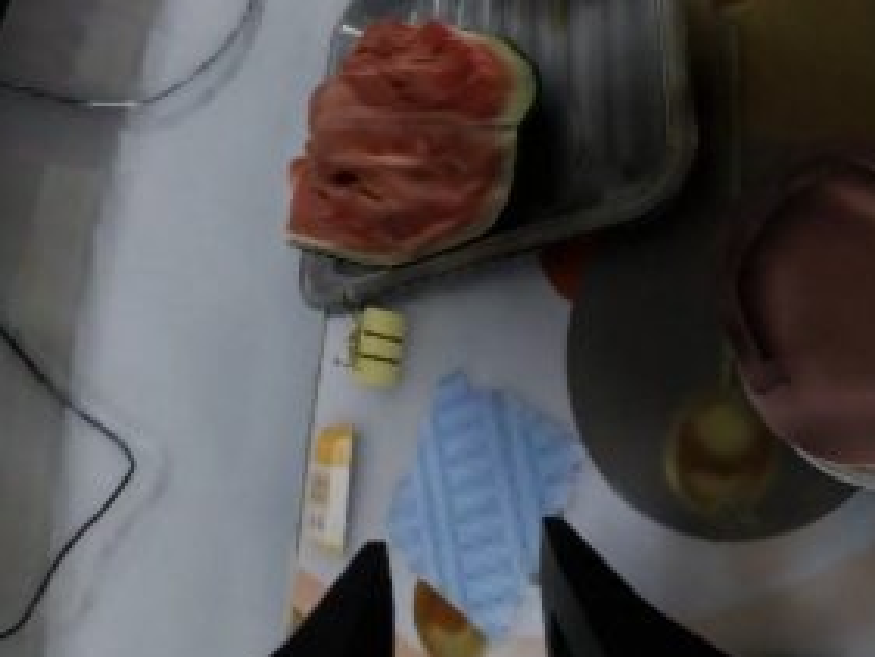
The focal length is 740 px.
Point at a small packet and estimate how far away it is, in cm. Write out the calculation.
Position in the image: (337, 462)
Edge pixels: (323, 550), (334, 427)
Size in pixels = sqrt((334 - 323)**2 + (550 - 427)**2) = 123 px
Physical size ~ 9.2 cm
Depth = focal length * physical size / size in pixels = 740 * 9.2 / 123 = 55.3 cm
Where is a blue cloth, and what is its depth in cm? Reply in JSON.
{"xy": [481, 512], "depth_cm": 42.5}
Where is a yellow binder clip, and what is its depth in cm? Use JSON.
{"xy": [365, 356], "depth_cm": 49.6}
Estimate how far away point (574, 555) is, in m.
0.09
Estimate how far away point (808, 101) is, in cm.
32.0
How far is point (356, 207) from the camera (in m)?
0.46
